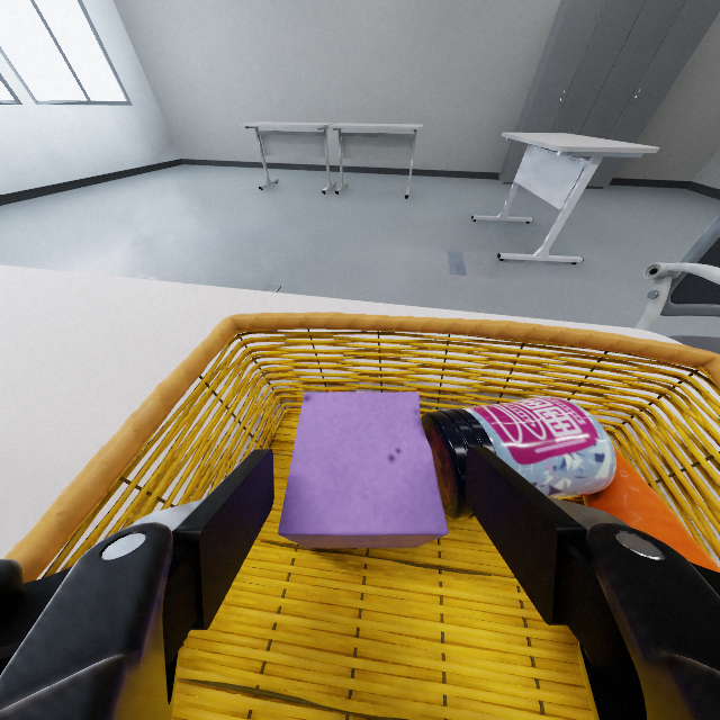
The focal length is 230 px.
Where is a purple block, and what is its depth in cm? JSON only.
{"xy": [342, 459], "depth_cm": 9.4}
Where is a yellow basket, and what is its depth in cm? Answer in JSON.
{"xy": [250, 664], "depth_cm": 9.6}
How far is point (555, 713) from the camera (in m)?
0.089
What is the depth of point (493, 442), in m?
0.107
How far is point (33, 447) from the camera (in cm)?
16.1
